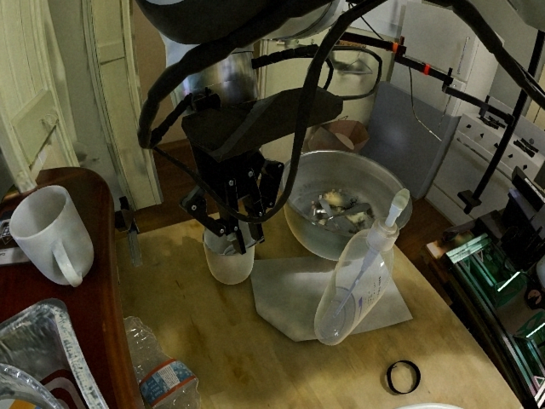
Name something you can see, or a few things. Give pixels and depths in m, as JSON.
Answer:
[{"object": "black bar clamp", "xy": [126, 222], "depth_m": 0.414}, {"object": "clear pump bottle", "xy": [367, 280], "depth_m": 0.252}, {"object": "white mug", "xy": [65, 247], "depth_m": 0.205}, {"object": "black band", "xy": [395, 391], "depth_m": 0.299}]

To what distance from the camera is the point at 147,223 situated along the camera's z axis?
1.740 meters

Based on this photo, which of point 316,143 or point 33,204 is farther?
point 316,143

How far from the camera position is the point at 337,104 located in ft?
0.702

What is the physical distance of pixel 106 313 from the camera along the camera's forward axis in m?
0.227

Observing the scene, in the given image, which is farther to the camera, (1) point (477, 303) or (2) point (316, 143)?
(2) point (316, 143)

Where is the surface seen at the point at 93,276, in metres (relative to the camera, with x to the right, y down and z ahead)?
(-0.218, 0.087, 0.255)

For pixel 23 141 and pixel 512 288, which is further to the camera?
pixel 512 288

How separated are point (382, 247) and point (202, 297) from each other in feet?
1.031

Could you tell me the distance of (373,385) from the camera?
316 mm

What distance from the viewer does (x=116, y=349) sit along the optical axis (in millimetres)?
202

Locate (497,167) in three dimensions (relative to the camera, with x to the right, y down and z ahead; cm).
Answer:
(164.4, -27.0, 138.3)

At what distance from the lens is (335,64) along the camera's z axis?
1806mm

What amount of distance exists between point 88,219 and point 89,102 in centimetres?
134.2

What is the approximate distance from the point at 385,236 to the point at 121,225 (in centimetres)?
40.3

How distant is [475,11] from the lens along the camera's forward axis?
0.079 meters

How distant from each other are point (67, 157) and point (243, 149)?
0.692m

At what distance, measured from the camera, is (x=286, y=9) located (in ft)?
0.293
